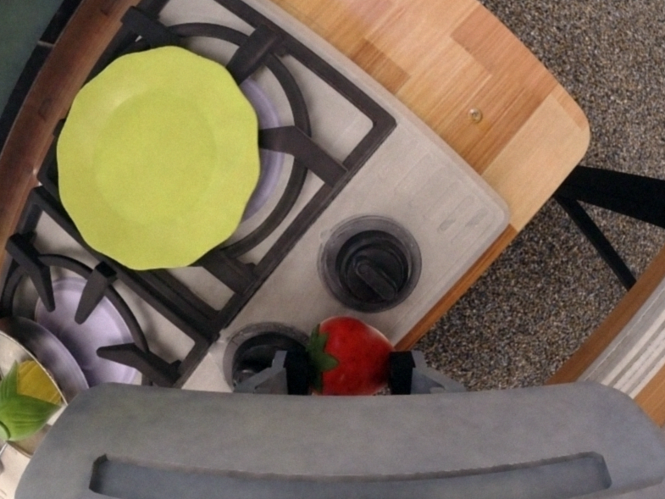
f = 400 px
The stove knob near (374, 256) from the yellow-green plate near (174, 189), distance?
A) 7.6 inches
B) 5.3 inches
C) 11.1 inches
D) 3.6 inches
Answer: D
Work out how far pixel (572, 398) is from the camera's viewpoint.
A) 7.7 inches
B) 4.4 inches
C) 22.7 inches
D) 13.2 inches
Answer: B
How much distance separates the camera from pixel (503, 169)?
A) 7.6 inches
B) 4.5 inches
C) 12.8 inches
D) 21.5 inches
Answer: A
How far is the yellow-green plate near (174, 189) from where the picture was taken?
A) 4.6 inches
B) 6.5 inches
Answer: B
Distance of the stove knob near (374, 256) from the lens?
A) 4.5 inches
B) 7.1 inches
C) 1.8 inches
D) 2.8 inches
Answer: B
